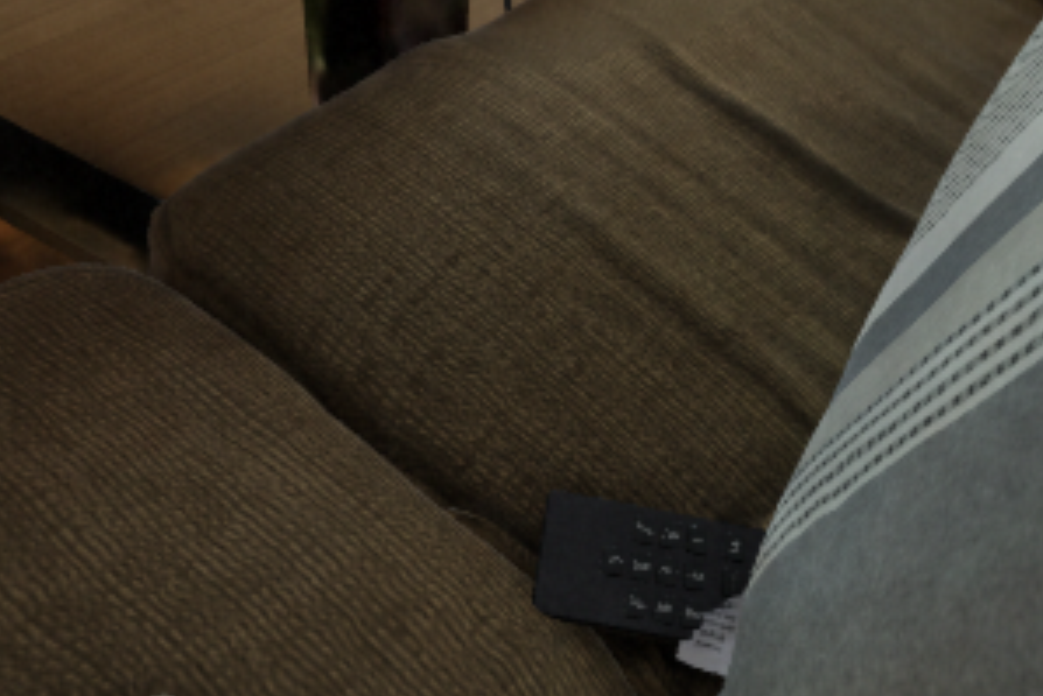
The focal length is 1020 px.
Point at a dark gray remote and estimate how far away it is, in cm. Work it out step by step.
Pixel: (631, 592)
Edge pixels: (633, 635), (657, 511)
Apparent size = sqrt((657 - 633)^2 + (635 - 511)^2) = 126 px
True size ≈ 4.5 cm
Distance = focal length * true size / apparent size = 1020 * 4.5 / 126 = 36.4 cm
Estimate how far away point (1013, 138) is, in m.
0.268
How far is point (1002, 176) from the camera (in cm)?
25.6
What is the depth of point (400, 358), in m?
0.397
